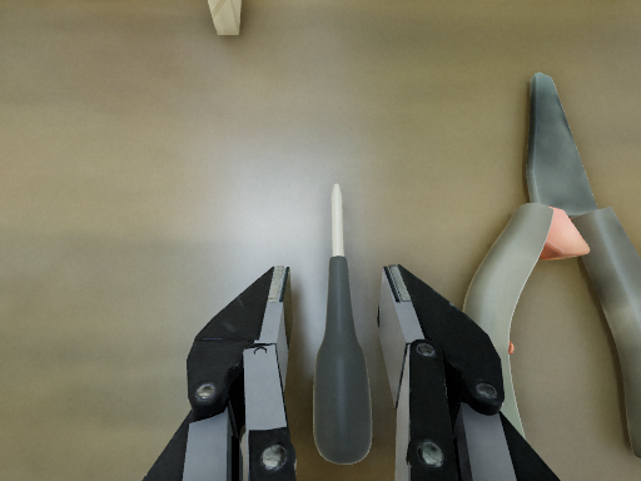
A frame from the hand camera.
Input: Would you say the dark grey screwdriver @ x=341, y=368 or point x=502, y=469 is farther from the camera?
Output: the dark grey screwdriver @ x=341, y=368
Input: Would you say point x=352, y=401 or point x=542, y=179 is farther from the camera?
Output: point x=542, y=179
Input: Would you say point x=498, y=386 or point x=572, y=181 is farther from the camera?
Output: point x=572, y=181
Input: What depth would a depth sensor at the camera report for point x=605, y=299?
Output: 13.2 centimetres
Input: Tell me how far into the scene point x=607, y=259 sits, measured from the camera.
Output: 12.9 centimetres
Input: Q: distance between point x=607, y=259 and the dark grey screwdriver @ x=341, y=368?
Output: 11.3 centimetres
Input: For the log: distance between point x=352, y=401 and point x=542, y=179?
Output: 12.3 centimetres
